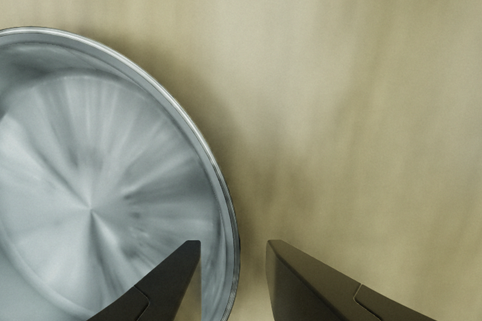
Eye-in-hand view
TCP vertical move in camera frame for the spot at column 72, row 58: up
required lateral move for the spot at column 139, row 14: left
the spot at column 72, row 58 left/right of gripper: left
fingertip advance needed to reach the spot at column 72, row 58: 2.2 centimeters
